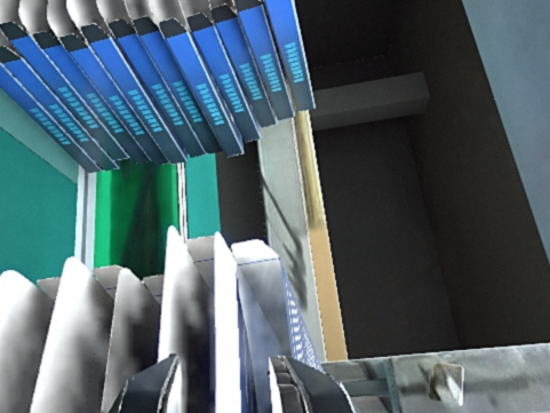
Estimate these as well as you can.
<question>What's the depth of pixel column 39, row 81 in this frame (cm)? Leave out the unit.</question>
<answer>32.6</answer>
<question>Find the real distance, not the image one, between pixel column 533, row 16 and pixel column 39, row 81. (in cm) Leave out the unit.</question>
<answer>64.9</answer>
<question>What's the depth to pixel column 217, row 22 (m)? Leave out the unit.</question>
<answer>0.295</answer>
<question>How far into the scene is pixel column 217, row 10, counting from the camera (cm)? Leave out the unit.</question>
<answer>28.5</answer>
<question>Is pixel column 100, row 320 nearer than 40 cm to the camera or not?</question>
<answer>yes</answer>
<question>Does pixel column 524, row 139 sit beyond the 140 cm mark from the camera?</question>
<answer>no</answer>
